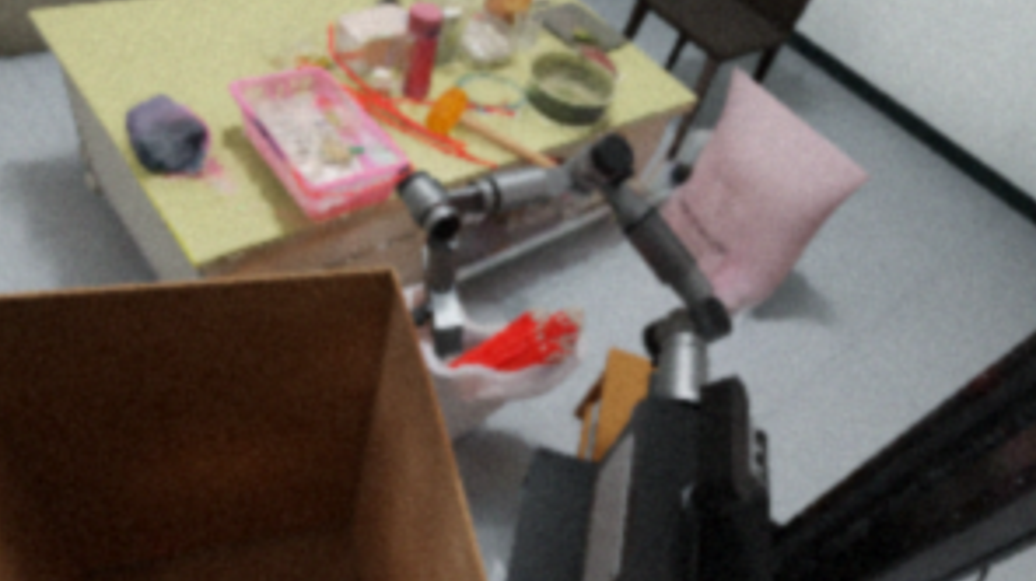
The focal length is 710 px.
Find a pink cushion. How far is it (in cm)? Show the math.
Pixel: (736, 246)
Opposite edges: (697, 158), (804, 249)
Size in the image = √((804 − 697)² + (249 − 158)²) = 140 px
Real size ≈ 41.8 cm
Distance = focal length × real size ÷ size in the image = 710 × 41.8 ÷ 140 = 212.0 cm
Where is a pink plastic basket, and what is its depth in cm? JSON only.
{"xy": [316, 197], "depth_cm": 126.4}
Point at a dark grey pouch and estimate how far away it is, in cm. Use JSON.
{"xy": [159, 145], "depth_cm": 128.2}
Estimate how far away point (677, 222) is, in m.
2.215
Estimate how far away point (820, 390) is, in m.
2.082
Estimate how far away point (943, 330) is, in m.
2.415
